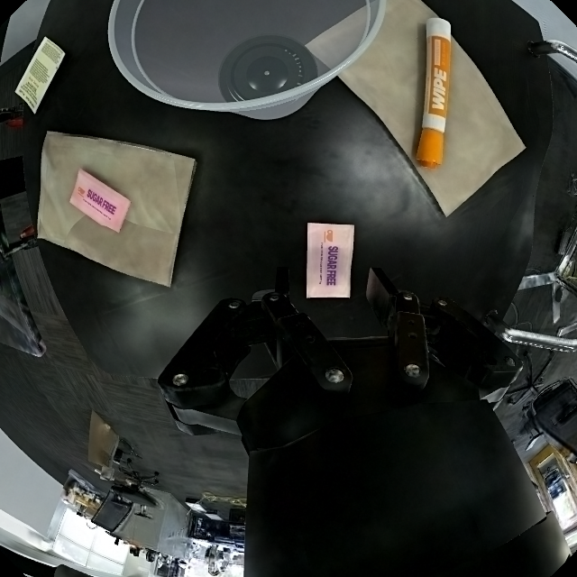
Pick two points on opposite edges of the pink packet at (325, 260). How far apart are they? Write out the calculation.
True size ≈ 3.4 cm
Edge pixels: (307, 260), (351, 260)
Size in pixels = 351 - 307 = 44 px
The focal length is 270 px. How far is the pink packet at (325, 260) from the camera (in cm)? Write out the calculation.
Distance from the camera = focal length * true size / size in pixels = 270 * 3.4 / 44 = 20.9 cm
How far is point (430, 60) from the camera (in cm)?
11.8
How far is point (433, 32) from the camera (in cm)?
10.4
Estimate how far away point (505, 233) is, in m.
0.187
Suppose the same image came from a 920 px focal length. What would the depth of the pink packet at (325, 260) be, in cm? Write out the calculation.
Distance from the camera = focal length * true size / size in pixels = 920 * 3.4 / 44 = 71.1 cm
